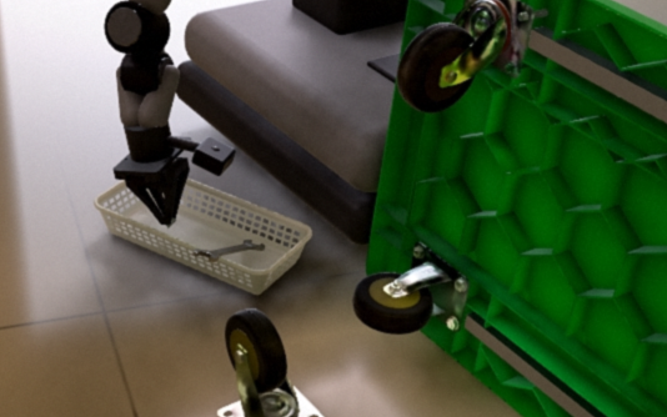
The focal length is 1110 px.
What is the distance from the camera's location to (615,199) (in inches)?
43.03

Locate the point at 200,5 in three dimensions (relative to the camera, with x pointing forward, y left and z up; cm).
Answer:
(216.9, 25.7, 39.2)

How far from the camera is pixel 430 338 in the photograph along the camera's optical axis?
135.8cm

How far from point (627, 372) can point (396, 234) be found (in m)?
0.37

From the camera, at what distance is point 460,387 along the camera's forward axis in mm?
1288

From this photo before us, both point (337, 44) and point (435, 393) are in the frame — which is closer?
point (435, 393)

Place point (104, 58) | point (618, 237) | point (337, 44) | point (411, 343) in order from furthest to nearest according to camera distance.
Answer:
point (104, 58) > point (337, 44) > point (411, 343) > point (618, 237)

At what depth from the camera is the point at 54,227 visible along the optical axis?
150.6 cm

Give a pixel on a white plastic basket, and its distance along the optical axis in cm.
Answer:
[139,231], 145.3 cm

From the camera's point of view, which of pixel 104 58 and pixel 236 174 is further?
pixel 104 58

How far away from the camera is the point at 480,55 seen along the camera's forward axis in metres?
1.12

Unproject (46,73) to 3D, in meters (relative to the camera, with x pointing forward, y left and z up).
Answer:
(1.884, 0.479, 0.226)

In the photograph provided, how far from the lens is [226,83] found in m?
1.59

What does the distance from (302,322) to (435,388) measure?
19.2 cm

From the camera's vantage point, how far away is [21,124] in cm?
173.4

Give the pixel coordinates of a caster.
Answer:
[437,74]

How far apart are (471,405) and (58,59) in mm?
1036

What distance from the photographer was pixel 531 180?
119.5 centimetres

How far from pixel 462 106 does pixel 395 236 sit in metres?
0.21

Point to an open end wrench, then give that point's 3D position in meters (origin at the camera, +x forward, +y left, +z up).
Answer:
(212,256), at (1.352, 0.146, -0.058)
